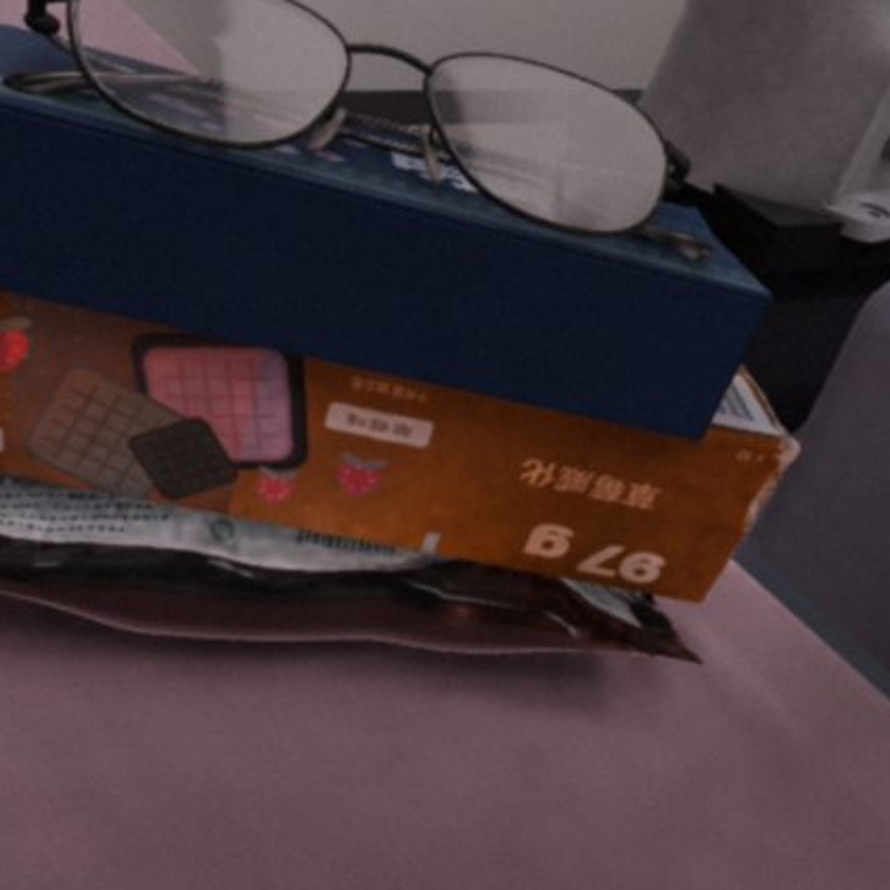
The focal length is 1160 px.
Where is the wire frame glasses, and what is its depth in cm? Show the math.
Position in the image: (235, 86)
Edges: (27, 7), (678, 190)
Size in pixels = √((678 − 27)² + (190 − 7)²) = 676 px
True size ≈ 13.1 cm
Distance from the camera = focal length × true size / size in pixels = 1160 × 13.1 / 676 = 22.5 cm
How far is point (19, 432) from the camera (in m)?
0.251
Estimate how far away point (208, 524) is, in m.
0.271
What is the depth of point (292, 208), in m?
0.213
